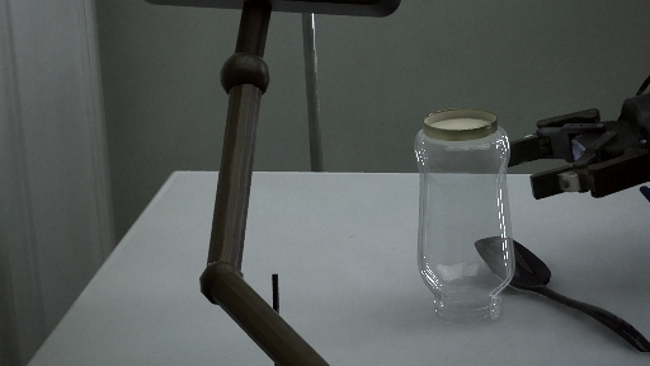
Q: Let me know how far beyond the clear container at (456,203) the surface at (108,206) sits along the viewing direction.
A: Approximately 0.96 m
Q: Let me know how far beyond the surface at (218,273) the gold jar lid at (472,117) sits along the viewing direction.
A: Approximately 0.73 m
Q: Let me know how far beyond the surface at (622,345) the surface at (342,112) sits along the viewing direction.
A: Approximately 0.88 m
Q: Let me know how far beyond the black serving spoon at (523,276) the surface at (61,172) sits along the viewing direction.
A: Approximately 0.63 m
